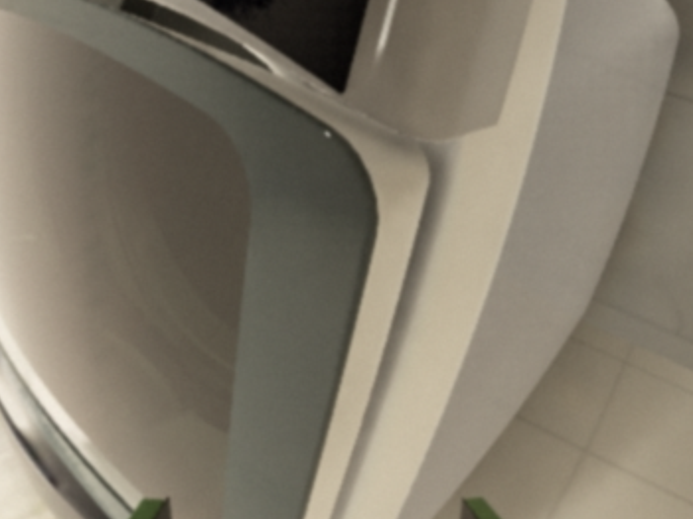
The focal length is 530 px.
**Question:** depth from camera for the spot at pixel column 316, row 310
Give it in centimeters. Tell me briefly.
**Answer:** Roughly 15.4 centimetres from the viewpoint.

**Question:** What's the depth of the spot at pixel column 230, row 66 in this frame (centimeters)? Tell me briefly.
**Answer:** Roughly 14.8 centimetres.

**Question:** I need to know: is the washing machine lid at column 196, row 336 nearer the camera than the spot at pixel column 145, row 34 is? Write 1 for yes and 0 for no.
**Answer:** 0

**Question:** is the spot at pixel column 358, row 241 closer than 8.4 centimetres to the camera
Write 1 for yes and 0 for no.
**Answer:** 0

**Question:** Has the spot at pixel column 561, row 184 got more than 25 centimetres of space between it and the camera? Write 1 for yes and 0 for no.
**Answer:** 1

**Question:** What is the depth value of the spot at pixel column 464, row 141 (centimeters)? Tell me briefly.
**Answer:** The camera is 15.7 centimetres from the spot at pixel column 464, row 141.

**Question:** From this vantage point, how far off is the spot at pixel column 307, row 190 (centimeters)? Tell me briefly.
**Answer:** It's roughly 14.2 centimetres from the lens.

